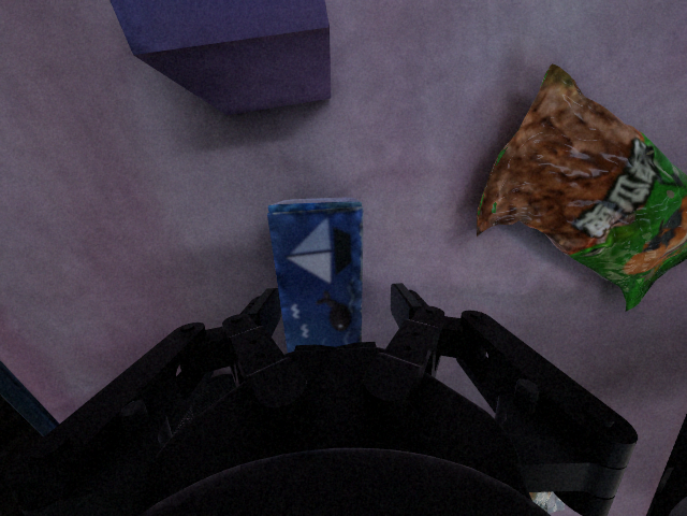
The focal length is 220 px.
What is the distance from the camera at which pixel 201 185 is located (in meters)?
0.155

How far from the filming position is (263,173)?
155 millimetres

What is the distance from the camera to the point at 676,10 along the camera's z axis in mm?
137

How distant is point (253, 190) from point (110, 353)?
20.1 cm

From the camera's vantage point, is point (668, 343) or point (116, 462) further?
point (668, 343)

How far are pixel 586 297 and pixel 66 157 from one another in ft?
1.406

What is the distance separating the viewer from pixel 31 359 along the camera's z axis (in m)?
0.194

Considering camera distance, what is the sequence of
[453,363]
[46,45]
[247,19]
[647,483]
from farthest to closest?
[647,483] > [453,363] > [46,45] > [247,19]

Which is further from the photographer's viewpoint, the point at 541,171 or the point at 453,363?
the point at 453,363

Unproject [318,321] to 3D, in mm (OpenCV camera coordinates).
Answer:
(-15, 38, 130)

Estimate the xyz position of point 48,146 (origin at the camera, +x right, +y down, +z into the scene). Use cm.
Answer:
(-19.4, -7.3, 14.3)

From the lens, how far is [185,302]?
18.4 cm

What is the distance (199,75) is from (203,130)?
0.200 ft

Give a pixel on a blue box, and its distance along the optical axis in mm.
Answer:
(301,258), 117 mm

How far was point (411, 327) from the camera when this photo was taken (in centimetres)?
8.2

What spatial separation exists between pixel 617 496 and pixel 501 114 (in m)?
0.558

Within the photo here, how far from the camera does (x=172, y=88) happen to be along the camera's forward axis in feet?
0.448

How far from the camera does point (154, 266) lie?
0.566 ft
